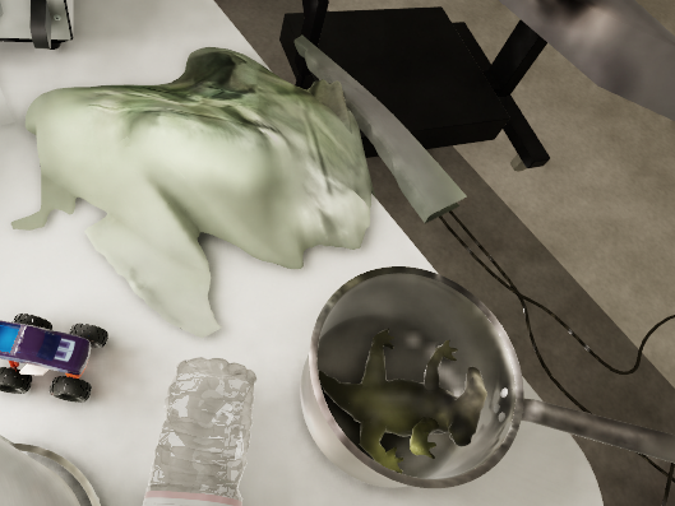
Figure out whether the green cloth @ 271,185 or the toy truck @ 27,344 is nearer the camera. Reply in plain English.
Between the toy truck @ 27,344 and the green cloth @ 271,185, the lens is nearest to the toy truck.
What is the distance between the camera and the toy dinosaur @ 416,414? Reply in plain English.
The depth of the toy dinosaur @ 416,414 is 40.1 cm.
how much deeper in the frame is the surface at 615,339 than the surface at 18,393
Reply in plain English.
Along the optical axis, the surface at 615,339 is offset behind the surface at 18,393 by 111.1 cm.
